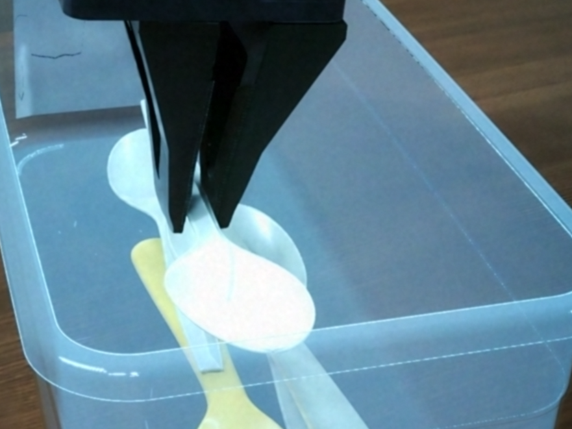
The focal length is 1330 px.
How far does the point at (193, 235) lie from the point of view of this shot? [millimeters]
460 millimetres

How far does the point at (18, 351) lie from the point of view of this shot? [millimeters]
434 millimetres

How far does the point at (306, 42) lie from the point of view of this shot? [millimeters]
337 millimetres

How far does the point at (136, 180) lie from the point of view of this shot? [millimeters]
523 millimetres

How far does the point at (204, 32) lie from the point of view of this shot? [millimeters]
328 millimetres

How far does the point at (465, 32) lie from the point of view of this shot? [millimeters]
684 millimetres

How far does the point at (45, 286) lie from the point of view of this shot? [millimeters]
285 millimetres

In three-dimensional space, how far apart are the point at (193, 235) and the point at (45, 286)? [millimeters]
176 millimetres

